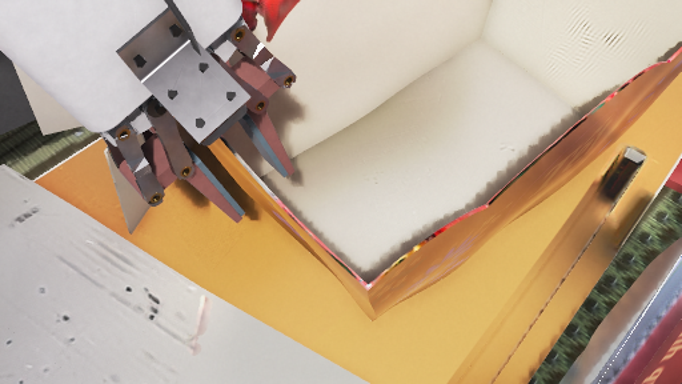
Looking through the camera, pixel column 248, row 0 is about 48.4 centimeters away.
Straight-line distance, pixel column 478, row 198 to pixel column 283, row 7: 21.0 centimeters.
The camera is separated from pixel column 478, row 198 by 57.1 centimeters.
